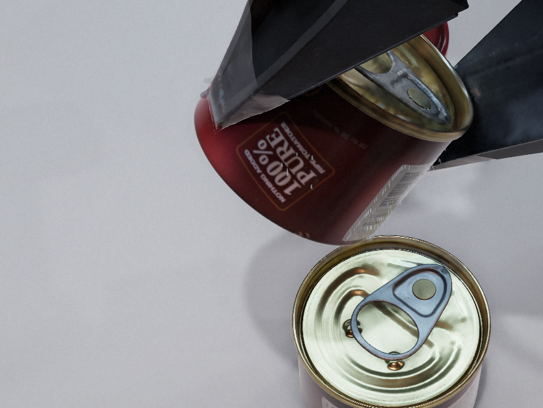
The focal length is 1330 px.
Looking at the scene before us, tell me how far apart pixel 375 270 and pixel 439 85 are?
7.8 centimetres

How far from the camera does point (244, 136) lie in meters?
0.293

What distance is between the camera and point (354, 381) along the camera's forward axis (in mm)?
359

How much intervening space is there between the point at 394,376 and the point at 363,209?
76 mm

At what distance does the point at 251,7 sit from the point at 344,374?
11.9 cm

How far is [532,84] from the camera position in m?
0.303

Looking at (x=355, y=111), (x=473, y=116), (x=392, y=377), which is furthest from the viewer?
(x=392, y=377)

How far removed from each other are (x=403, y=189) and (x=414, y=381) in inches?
3.03

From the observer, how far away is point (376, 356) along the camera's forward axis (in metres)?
0.361

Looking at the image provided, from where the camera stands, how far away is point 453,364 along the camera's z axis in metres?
0.360

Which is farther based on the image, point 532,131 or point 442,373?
point 442,373

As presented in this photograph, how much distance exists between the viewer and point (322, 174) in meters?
0.289

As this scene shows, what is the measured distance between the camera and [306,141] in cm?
28.6

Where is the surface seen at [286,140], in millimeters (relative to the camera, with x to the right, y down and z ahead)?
(3, -14, 288)

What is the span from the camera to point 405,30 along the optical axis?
0.244 m

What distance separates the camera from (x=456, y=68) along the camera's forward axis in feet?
1.051

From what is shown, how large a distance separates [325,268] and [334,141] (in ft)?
0.324

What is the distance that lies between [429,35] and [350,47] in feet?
0.564

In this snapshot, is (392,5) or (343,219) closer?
(392,5)

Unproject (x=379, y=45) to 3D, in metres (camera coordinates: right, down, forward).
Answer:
(0.020, -0.030, 0.251)

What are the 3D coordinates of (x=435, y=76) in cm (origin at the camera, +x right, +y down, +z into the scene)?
(3.9, -3.0, 31.8)

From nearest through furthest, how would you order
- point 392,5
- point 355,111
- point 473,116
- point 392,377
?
point 392,5 < point 355,111 < point 473,116 < point 392,377

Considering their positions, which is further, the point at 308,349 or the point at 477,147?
the point at 308,349
